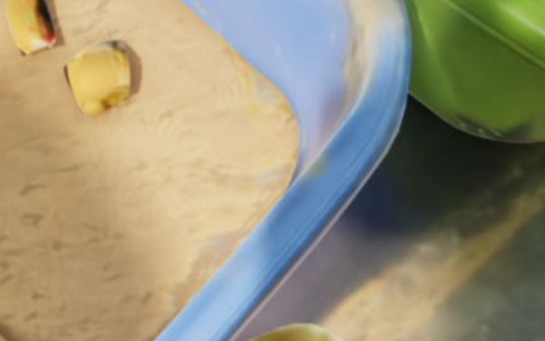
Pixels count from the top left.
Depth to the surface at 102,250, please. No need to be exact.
About 27 centimeters.
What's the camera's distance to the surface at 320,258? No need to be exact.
About 27 centimeters.
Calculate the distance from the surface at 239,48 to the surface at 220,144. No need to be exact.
About 5 centimeters.
